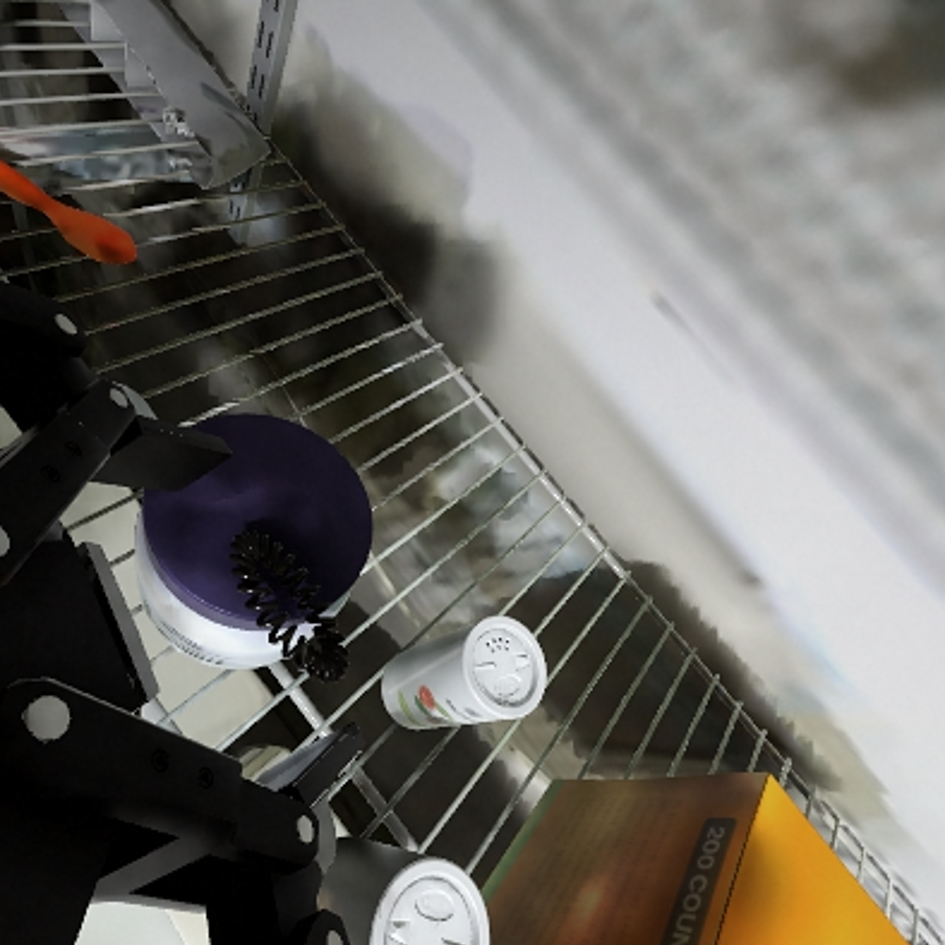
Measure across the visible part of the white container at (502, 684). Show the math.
Real size: about 4.0 cm
Edges: (458, 629), (469, 723)
Apparent size = sqrt((469 - 458)^2 + (723 - 629)^2) = 95 px
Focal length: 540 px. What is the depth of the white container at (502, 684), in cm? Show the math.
Distance from the camera = focal length * real size / apparent size = 540 * 4.0 / 95 = 22.7 cm
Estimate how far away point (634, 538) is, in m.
0.413
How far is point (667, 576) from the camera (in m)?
0.408
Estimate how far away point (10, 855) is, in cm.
6.4
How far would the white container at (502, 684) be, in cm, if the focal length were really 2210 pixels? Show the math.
Distance from the camera = focal length * real size / apparent size = 2210 * 4.0 / 95 = 93.1 cm
